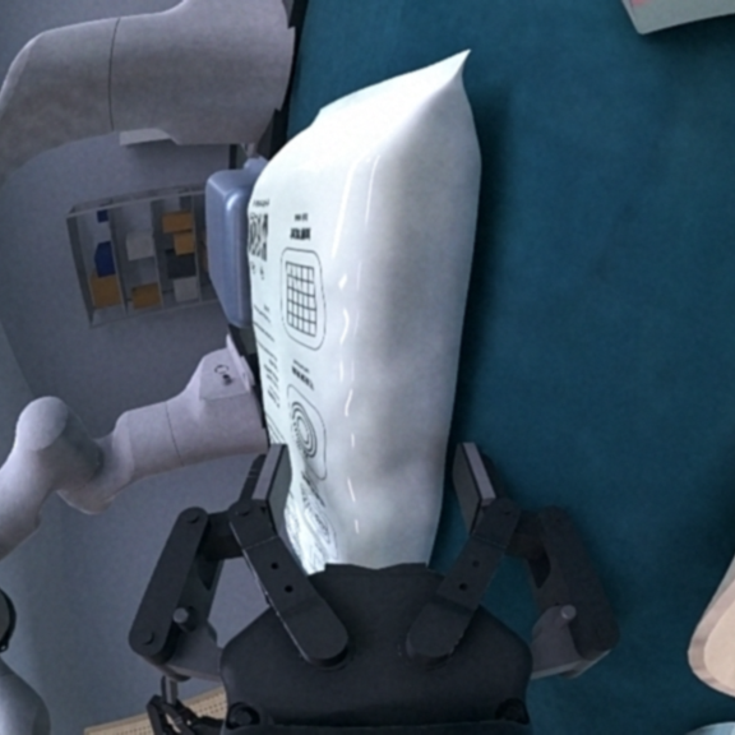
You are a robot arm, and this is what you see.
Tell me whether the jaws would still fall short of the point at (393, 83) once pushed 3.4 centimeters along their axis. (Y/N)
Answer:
N
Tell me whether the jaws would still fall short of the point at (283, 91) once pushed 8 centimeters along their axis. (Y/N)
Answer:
Y
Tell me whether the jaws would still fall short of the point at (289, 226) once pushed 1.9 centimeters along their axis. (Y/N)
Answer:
N
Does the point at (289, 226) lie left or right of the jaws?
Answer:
Going by the photo, left.
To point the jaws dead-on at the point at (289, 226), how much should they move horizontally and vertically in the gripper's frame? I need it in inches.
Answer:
Shift 1.3 inches left and 3.9 inches up.
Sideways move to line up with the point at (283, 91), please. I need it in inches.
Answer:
Estimate: 2.7 inches left.
